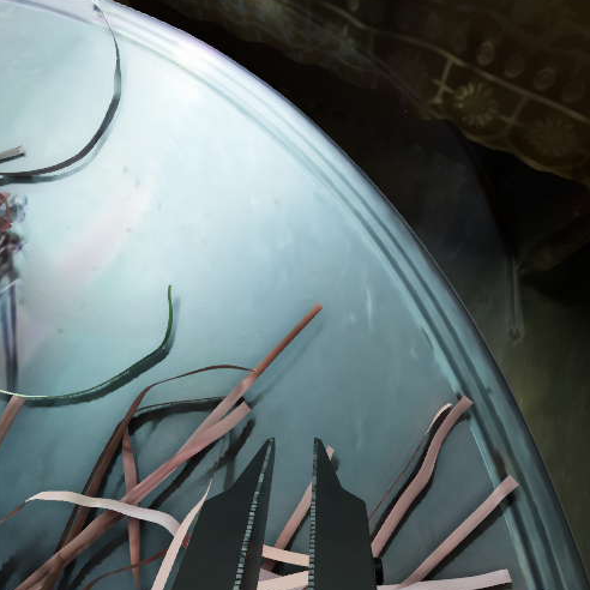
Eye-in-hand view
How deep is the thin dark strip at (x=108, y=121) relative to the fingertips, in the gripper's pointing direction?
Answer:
7.1 in
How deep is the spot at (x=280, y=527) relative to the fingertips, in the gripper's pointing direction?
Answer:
1.8 in
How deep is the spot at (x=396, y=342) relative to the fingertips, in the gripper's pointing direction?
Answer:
3.9 in
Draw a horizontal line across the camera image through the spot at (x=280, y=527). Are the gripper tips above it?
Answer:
Yes
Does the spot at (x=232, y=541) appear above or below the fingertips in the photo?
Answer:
Below
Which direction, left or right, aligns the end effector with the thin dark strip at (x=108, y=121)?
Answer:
Left
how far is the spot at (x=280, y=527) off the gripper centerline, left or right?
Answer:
Left by 0.5 in
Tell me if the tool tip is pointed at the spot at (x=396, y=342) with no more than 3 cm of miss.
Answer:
No
